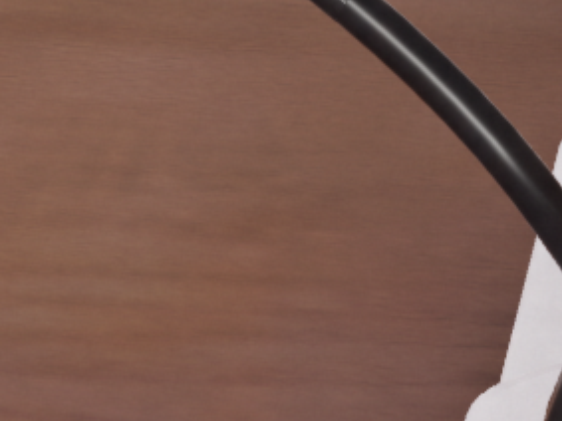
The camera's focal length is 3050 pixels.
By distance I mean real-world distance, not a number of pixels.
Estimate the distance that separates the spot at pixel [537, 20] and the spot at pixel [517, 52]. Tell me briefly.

I'd say 9 mm.

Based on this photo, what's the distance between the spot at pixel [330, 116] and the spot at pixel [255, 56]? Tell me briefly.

Looks like 21 mm.

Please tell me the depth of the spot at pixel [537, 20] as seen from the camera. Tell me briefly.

Maybe 481 mm.

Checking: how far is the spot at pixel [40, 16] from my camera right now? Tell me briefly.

Roughly 493 mm from the viewpoint.

